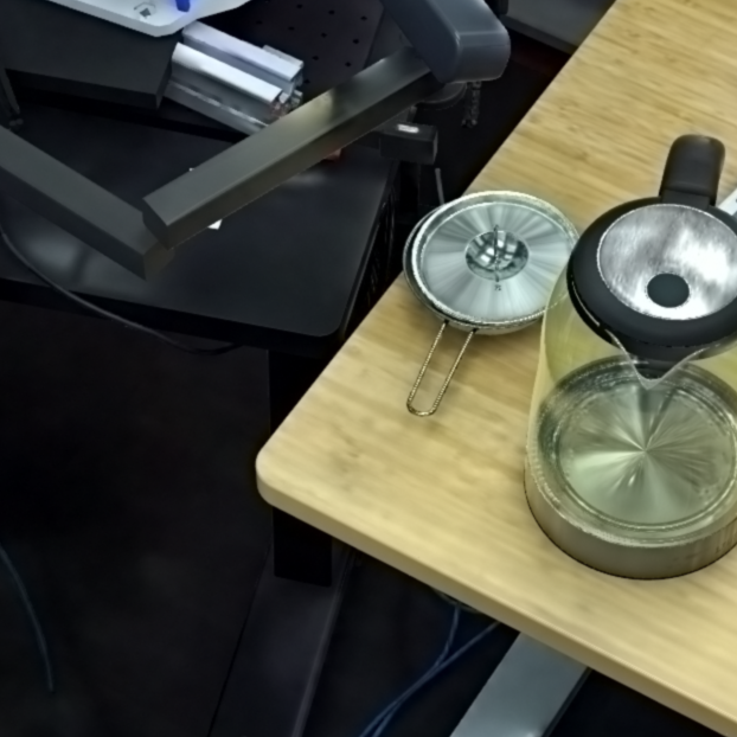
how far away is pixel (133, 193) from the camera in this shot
about 5.9 ft

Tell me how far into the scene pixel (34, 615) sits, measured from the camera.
about 8.0 ft

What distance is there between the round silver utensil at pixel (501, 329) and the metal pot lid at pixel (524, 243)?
about 0.2 ft

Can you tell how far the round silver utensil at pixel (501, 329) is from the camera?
about 5.6 ft

